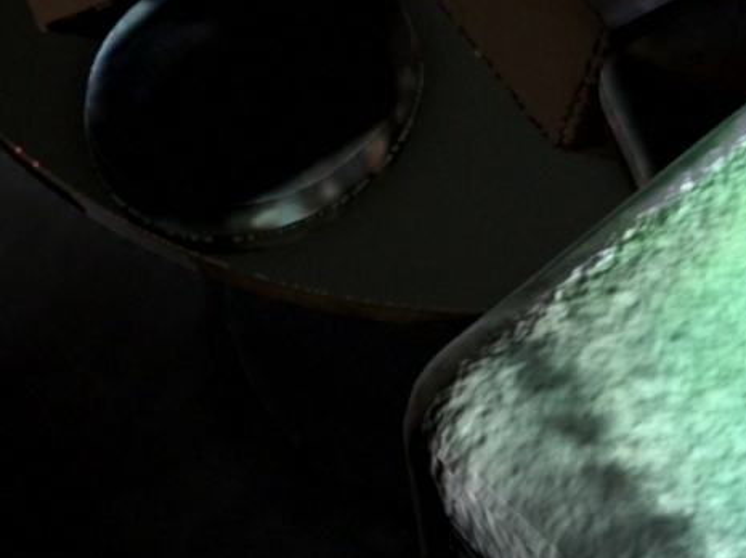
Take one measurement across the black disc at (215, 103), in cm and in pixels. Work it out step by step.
Physical size: about 10.3 cm
Endpoints: (88, 146), (416, 37)
Apparent size = sqrt((416 - 88)^2 + (146 - 37)^2) = 346 px
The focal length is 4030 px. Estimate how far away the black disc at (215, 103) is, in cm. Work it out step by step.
Distance = focal length * physical size / apparent size = 4030 * 10.3 / 346 = 120.0 cm
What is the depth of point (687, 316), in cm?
66.8
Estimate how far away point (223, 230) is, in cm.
118.6
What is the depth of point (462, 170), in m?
1.20
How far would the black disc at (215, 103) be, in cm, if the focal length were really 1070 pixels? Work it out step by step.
Distance = focal length * physical size / apparent size = 1070 * 10.3 / 346 = 31.9 cm
